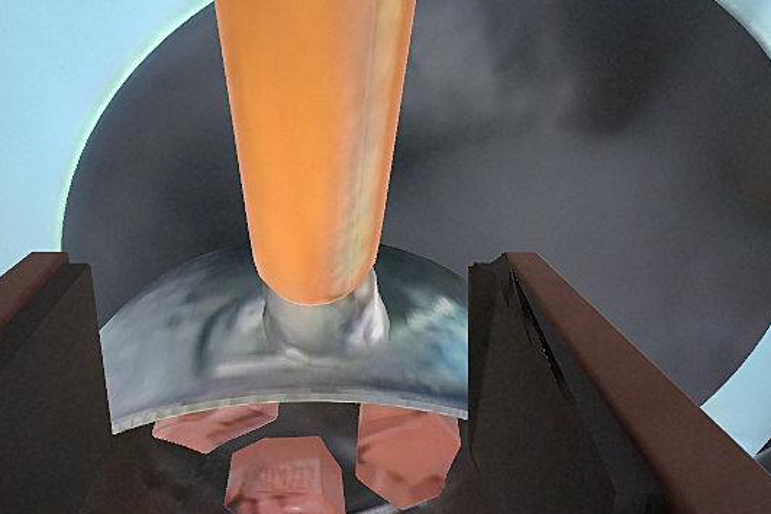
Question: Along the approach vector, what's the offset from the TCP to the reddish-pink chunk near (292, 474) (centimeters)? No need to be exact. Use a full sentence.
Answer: Along the gripper's pointing direction, the reddish-pink chunk near (292, 474) lies ahead of the fingertips by 12 cm.

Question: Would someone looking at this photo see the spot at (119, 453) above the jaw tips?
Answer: No.

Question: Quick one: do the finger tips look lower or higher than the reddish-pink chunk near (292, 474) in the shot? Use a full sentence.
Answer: The finger tips are higher in the shot.

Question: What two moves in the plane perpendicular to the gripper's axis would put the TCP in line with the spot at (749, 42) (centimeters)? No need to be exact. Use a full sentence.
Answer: The in-plane displacement from the gripper axis to the spot at (749, 42) amounts to 12 cm right and 3 cm up.

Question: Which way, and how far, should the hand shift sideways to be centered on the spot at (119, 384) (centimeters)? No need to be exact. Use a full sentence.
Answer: To line the gripper up with the spot at (119, 384), it needs to move 4 cm left.

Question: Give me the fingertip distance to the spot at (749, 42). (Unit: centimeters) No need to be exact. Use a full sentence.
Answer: Right now, the spot at (749, 42) is 17 cm from the gripper tips.

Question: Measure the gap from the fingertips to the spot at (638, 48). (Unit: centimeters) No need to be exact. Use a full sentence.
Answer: Distance from the claw tips to the spot at (638, 48) is estimated at 15 cm.

